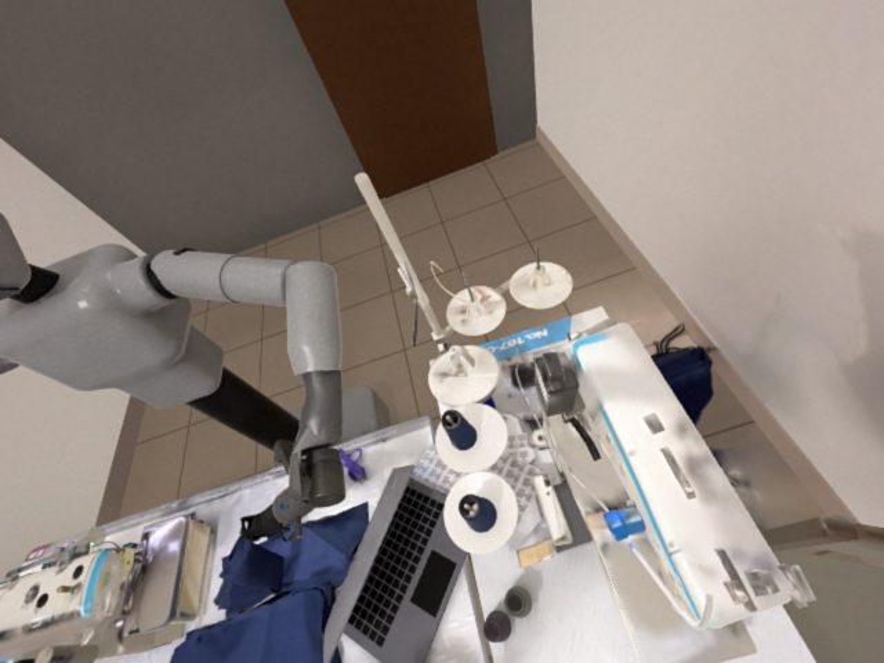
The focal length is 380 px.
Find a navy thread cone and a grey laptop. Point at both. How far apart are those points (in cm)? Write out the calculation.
Navy thread cone: pixel (459, 434), depth ≈ 66.4 cm
Grey laptop: pixel (391, 612), depth ≈ 76.4 cm
Gap across the image ≈ 40.2 cm
Depth gap = 76.4 − 66.4 = 10.0 cm
Distance = √(gap across the image² + depth gap²) = √(40.2² + 10.0²) = 41.4 cm
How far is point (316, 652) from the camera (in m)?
0.74
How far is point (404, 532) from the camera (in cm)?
84.2
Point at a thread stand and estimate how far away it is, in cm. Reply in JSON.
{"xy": [467, 379], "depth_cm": 80.5}
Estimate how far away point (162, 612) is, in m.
0.79
